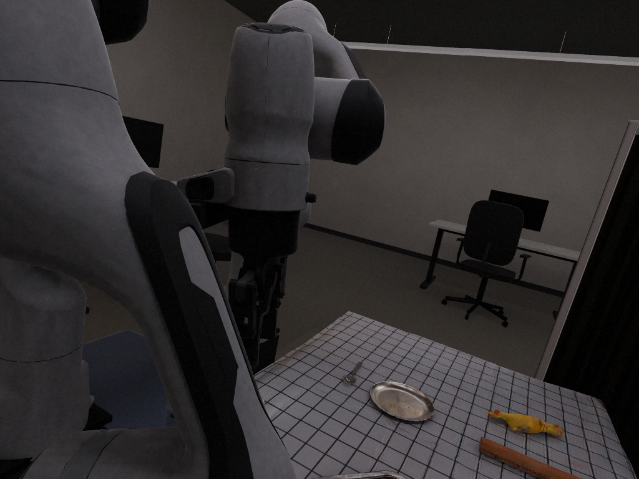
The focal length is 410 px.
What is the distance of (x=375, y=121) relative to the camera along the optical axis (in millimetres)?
463

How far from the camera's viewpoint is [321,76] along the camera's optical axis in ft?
2.013

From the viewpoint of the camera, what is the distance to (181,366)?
21.6 centimetres

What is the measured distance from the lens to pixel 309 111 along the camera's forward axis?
399 mm

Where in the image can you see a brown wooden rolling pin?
[505,452]

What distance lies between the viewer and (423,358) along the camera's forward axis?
3.662 ft

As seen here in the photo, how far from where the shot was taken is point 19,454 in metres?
0.548

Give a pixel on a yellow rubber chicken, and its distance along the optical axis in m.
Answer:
(526,421), 0.848 m

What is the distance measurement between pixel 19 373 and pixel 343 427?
0.519m

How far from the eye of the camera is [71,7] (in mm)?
220

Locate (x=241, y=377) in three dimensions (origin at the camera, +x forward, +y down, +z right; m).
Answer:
(0.246, 0.083, -0.047)

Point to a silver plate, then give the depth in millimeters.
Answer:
(400, 395), 905 millimeters

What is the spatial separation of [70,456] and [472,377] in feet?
3.270

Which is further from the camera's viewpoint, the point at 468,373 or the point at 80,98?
the point at 468,373

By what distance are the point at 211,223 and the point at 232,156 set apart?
0.080 meters

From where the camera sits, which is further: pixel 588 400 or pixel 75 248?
pixel 588 400

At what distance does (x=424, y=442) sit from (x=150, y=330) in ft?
2.277

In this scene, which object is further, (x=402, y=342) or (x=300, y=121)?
(x=402, y=342)

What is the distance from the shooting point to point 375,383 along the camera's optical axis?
35.98 inches

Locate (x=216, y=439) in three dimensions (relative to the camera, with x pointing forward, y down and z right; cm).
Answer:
(22.0, 10.7, -5.5)
